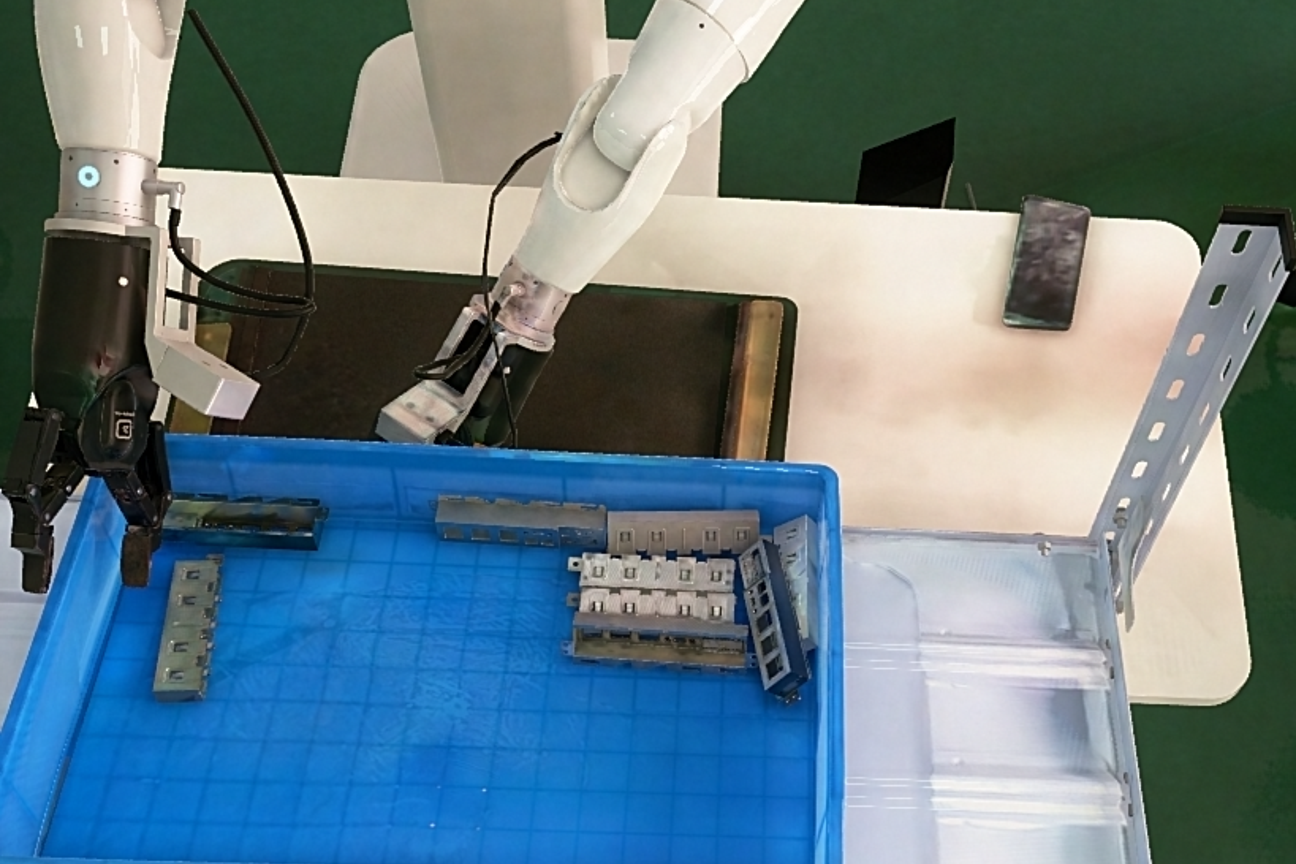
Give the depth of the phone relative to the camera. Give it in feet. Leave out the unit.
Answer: 5.8
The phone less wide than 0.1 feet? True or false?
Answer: false
